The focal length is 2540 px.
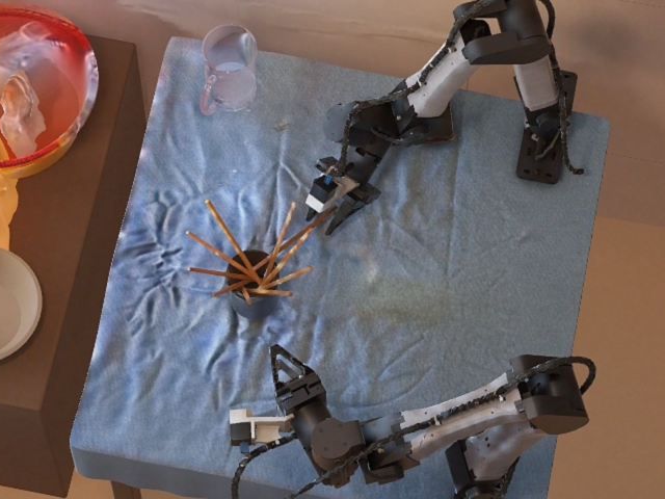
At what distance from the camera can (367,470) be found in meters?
3.50

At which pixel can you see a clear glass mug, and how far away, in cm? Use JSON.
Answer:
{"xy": [236, 47], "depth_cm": 405.3}

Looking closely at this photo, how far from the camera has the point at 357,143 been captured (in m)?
3.88

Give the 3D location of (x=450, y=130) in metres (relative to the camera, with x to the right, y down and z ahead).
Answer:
(0.189, -0.191, 4.066)

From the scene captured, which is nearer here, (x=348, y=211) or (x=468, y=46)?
(x=468, y=46)

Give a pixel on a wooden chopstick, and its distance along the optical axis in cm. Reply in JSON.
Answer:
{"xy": [221, 222], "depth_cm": 383.3}

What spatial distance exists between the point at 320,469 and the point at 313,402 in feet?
0.31

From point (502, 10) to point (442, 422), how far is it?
2.080ft

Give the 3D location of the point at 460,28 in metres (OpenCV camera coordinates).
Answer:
(0.188, -0.324, 3.722)

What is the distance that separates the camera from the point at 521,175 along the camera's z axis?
4.04m

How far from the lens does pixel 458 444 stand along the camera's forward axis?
12.170 ft

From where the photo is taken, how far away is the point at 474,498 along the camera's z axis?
372.1 cm

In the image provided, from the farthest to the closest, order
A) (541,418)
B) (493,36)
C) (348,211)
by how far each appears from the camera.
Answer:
(348,211) → (493,36) → (541,418)

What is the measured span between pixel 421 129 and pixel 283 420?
572mm

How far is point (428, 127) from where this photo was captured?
387.4 centimetres

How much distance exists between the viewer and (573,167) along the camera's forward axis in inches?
157.11

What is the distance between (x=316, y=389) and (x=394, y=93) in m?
0.54

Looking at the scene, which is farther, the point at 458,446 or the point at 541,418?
the point at 458,446

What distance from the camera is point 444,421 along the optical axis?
349.1 centimetres
